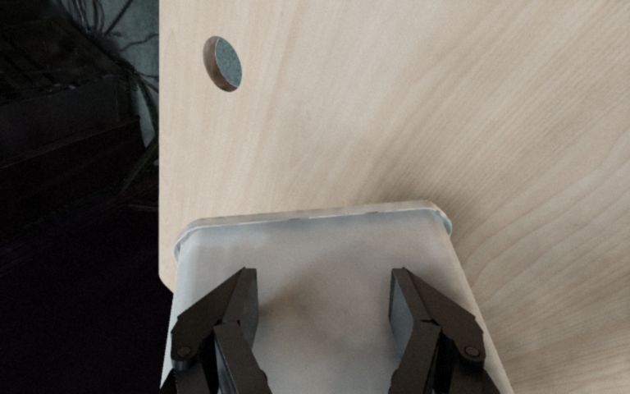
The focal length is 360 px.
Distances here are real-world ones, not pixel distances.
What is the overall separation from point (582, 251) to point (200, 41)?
0.34 meters

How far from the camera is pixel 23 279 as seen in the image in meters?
1.42

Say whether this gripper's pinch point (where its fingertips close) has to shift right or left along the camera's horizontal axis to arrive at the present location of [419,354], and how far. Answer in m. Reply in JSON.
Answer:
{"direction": "right", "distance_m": 0.028}

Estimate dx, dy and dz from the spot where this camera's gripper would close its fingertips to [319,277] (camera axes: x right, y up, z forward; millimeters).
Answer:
(-2, 1, 18)

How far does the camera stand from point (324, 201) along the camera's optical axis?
0.34m

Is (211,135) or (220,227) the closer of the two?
(220,227)

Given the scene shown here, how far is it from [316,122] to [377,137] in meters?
0.06

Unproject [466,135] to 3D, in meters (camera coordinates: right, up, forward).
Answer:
(0.098, 0.040, 0.230)

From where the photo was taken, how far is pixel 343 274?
18.6cm

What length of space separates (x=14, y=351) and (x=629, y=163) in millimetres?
1825

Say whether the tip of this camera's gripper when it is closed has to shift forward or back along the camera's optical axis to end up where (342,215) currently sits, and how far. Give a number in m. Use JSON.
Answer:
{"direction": "forward", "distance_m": 0.045}

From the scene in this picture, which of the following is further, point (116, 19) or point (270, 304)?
point (116, 19)

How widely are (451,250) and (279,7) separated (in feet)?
0.68

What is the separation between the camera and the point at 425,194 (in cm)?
27.0

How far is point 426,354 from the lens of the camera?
10.8 cm

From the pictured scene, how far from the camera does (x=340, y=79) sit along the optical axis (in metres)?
0.26

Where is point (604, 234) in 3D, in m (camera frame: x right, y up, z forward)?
(0.174, -0.022, 0.213)

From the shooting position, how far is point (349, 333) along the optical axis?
16.2 centimetres

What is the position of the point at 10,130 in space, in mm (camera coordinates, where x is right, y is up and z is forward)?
(-1083, 238, 1263)

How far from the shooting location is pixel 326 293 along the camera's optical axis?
178mm

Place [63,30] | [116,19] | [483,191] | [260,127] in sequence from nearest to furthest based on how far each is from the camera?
[483,191]
[260,127]
[116,19]
[63,30]

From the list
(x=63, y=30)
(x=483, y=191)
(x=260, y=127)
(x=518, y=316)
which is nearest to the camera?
(x=483, y=191)

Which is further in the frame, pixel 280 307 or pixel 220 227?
pixel 220 227

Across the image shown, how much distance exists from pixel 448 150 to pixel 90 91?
1.58 meters

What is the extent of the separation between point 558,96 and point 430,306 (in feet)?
0.47

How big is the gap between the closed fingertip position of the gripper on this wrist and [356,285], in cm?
2.2

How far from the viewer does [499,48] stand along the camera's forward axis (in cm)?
19.7
